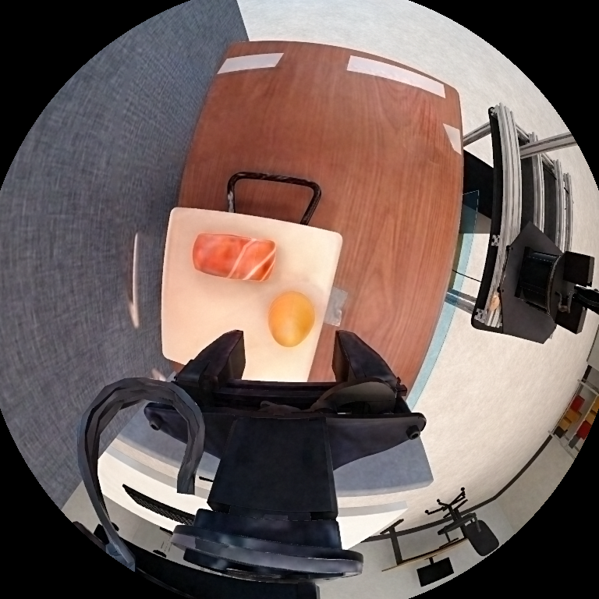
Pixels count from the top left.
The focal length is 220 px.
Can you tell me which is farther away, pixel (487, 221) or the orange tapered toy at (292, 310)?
Pixel (487, 221).
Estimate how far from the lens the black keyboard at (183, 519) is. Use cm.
It's roughly 34.6 centimetres from the lens.
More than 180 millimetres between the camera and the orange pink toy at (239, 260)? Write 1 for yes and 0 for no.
0
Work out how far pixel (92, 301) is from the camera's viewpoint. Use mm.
About 139 millimetres.
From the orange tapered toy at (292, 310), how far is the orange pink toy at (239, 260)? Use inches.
I'd say 1.8 inches.
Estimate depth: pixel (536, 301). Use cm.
19.4 centimetres.
